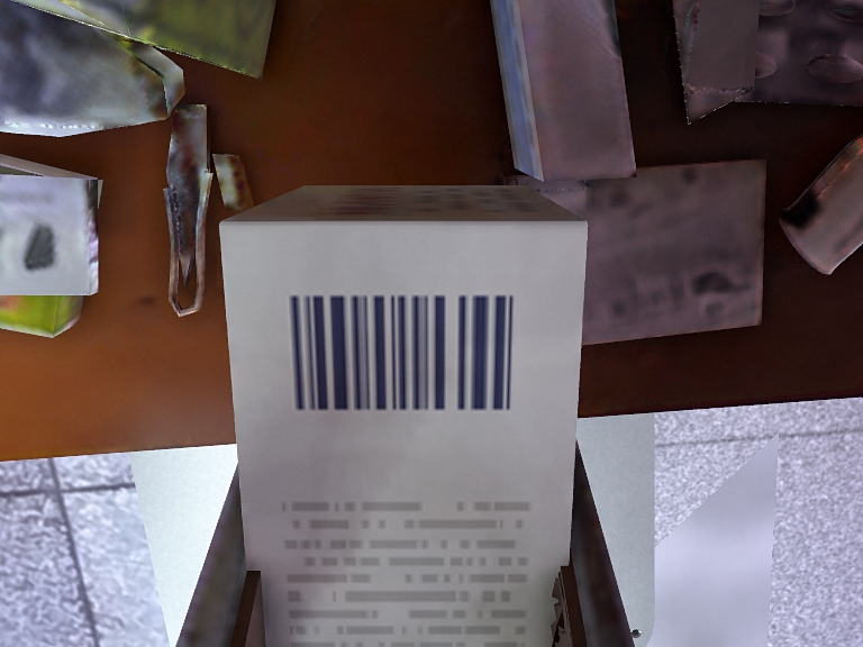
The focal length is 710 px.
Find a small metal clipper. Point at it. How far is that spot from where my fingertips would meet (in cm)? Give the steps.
Where the fingertips would meet: at (413, 459), depth ≈ 13.7 cm
Small metal clipper: at (180, 171), depth ≈ 22.0 cm
Forward = object depth − fingertip depth = 22.0 − 13.7 = 8.3 cm
Right of the fingertips ≈ -7.4 cm
Down from the fingertips ≈ -7.3 cm
Distance = √(forward² + right² + down²) = √(8.3² + (-7.4)² + (-7.3)²) = 13.3 cm
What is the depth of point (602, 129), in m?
0.16
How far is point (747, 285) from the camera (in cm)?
22.8
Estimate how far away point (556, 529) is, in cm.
10.4
